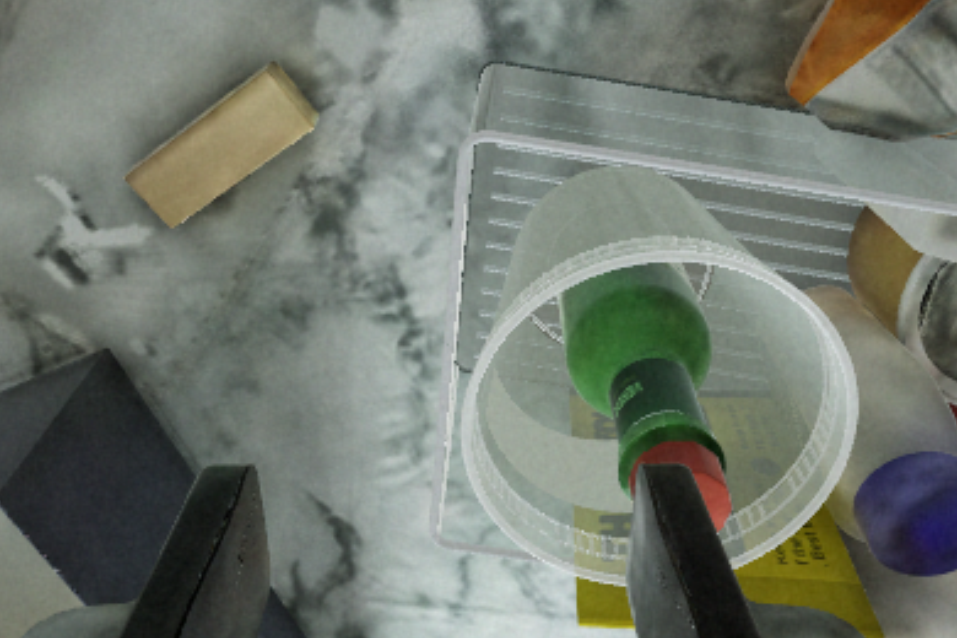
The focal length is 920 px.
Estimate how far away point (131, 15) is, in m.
0.349
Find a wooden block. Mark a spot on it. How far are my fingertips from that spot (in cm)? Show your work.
Where the fingertips would meet: pixel (446, 504), depth ≈ 13.2 cm
Wooden block: pixel (253, 111), depth ≈ 34.8 cm
Forward = object depth - fingertip depth = 34.8 - 13.2 = 21.6 cm
Right of the fingertips ≈ -7.6 cm
Down from the fingertips ≈ -12.8 cm
Total distance = √(forward² + right² + down²) = √(21.6² + (-7.6)² + (-12.8)²) = 26.2 cm
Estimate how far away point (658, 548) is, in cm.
10.8
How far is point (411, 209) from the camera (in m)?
0.382
